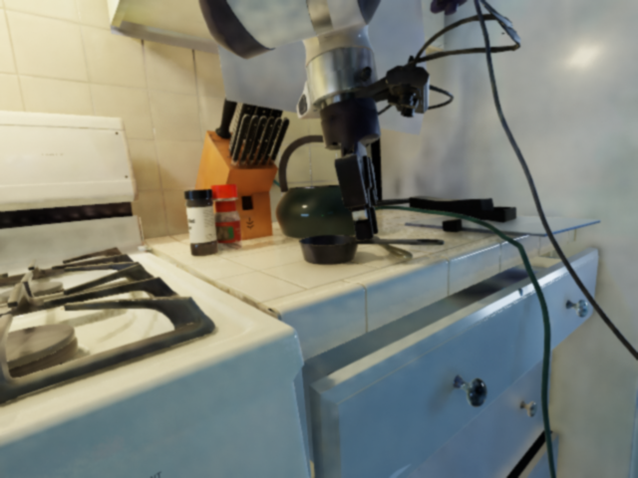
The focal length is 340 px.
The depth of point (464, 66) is 89 cm.
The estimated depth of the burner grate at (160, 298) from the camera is 27 cm.
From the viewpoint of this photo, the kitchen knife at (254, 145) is 61 cm away.
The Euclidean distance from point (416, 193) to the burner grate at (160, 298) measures 93 cm.
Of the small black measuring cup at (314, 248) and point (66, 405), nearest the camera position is point (66, 405).
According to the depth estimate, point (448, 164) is 97 cm from the camera.
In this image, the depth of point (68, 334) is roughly 30 cm.
